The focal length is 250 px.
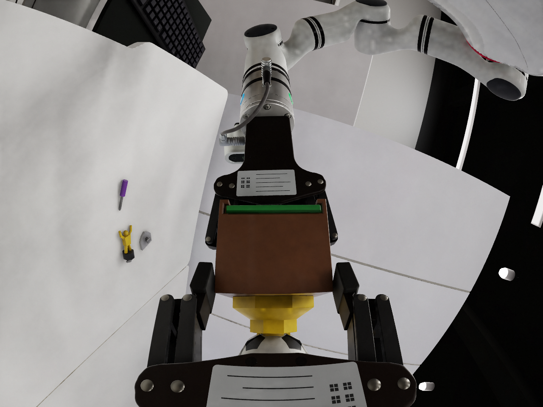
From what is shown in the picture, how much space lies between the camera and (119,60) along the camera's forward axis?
0.877 feet

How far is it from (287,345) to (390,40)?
46.1cm

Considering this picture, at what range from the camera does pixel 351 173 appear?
0.72m

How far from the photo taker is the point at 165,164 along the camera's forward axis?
1.656 ft

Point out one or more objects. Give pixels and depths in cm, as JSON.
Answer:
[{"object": "brown box", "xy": [242, 256], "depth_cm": 12.0}]

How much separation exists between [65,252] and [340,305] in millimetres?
380

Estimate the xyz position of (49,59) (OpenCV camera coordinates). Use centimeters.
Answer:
(-24.4, -15.8, 16.0)

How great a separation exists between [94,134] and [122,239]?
219 millimetres

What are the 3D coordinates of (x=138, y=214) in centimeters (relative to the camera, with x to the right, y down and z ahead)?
(-27.2, 2.2, 45.9)

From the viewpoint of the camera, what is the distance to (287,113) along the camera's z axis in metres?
0.23

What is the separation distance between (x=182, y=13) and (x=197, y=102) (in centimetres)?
23.0

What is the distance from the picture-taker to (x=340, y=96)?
89.5 centimetres

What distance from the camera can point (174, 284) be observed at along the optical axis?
0.75 m

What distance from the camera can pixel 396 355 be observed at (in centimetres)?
7.0

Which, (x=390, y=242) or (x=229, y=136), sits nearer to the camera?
(x=229, y=136)

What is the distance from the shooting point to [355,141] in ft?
2.29

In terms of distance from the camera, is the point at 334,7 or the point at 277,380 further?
the point at 334,7

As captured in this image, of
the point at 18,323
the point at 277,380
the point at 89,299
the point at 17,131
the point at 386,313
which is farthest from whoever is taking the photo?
the point at 89,299
